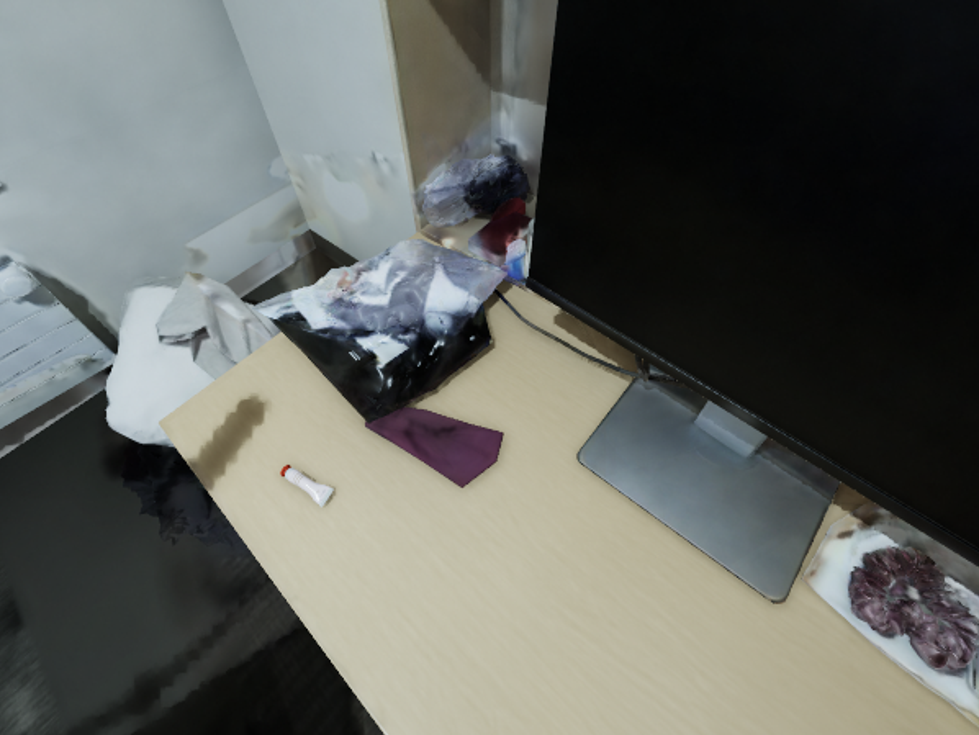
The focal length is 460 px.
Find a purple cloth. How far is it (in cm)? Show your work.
Position in the image: (460, 459)
Endpoints: (365, 425), (494, 463)
Size in the image = sqrt((494 - 365)**2 + (463 - 425)**2) = 134 px
Real size ~ 18.6 cm
Distance = focal length * real size / size in the image = 460 * 18.6 / 134 = 63.9 cm
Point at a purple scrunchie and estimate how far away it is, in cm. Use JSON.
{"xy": [868, 590], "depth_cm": 47.0}
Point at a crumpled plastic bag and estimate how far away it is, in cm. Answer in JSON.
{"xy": [400, 375], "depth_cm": 66.6}
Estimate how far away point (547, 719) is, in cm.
44.3
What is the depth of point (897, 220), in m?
0.28
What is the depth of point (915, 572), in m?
0.48
